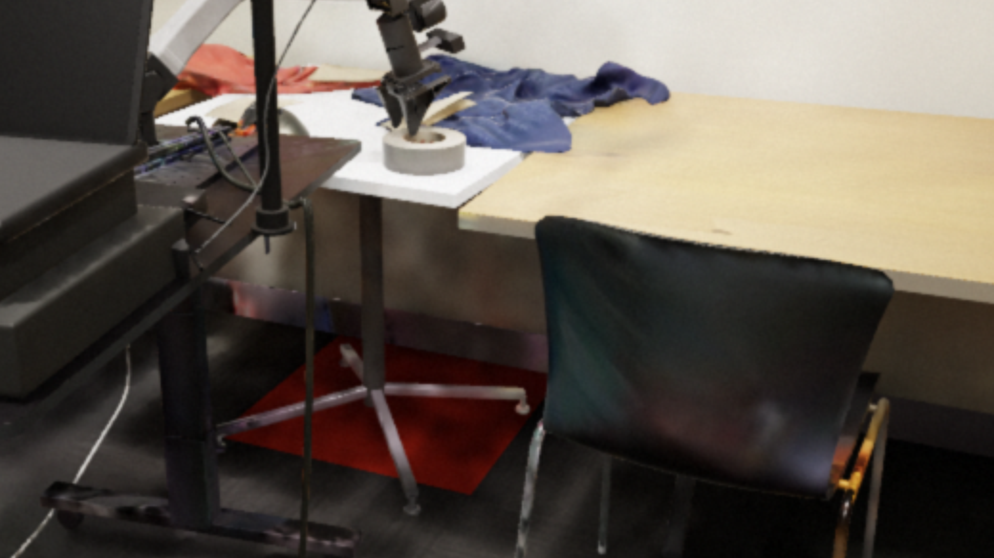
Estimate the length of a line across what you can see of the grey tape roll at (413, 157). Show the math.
Actual span: about 14.5 cm
Edge pixels: (382, 150), (465, 150)
Span in the image = 465 - 382 = 83 px
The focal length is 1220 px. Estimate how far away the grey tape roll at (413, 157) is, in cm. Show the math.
Distance = focal length * actual span / span in the image = 1220 * 14.5 / 83 = 213.1 cm
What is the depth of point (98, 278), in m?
1.267
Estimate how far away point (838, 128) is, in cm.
234.1
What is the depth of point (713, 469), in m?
1.638
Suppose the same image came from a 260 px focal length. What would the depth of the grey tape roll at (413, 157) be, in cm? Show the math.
Distance = focal length * actual span / span in the image = 260 * 14.5 / 83 = 45.4 cm
